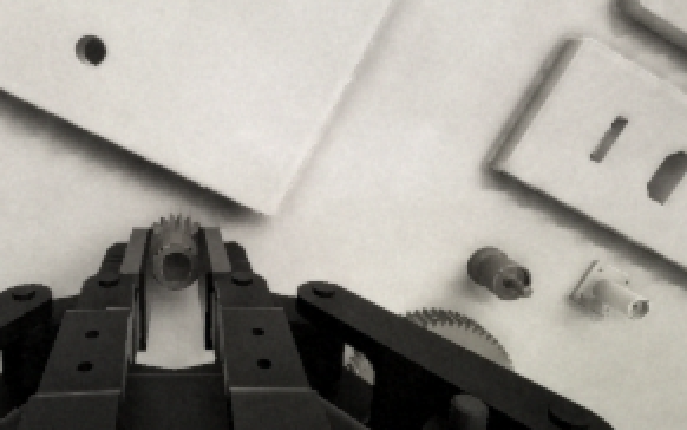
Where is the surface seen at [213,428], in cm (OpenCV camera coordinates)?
(-2.1, 3.1, 7.1)

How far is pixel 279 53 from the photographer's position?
0.142 m

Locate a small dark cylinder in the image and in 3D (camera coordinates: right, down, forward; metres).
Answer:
(487, 270), at (0.042, 0.017, 0.195)

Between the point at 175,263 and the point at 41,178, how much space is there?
5.5 cm

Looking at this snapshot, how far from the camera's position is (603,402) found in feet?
0.808

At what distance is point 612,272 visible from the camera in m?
0.224

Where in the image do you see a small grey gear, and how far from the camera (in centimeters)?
(166,268), 15.1 centimeters

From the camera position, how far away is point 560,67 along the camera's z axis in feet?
0.606

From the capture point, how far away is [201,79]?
136 mm

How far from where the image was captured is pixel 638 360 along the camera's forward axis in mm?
244

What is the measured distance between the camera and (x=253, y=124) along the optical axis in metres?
0.146

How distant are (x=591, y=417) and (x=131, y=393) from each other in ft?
0.230

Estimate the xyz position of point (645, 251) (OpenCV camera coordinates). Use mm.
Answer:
(102, 10, 227)

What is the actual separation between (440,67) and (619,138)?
65 mm

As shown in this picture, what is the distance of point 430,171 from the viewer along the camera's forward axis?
187 millimetres
